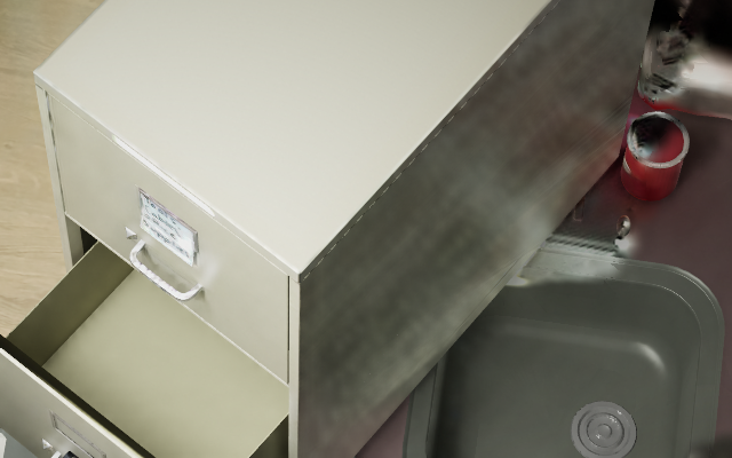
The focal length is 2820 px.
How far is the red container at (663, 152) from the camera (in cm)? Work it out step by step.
Physical size ~ 8.0 cm
Edge pixels: (625, 151), (682, 161)
Size in pixels = sqrt((682 - 625)**2 + (161 - 151)**2) = 58 px
Depth = focal length * physical size / size in pixels = 2820 * 8.0 / 58 = 389.0 cm
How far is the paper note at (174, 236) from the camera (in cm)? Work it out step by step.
Physical size ~ 7.8 cm
Edge pixels: (141, 210), (194, 251)
Size in pixels = sqrt((194 - 141)**2 + (251 - 210)**2) = 67 px
Depth = focal length * physical size / size in pixels = 2820 * 7.8 / 67 = 328.3 cm
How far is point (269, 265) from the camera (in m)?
3.028
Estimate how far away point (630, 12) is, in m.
3.471
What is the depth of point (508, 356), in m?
3.970
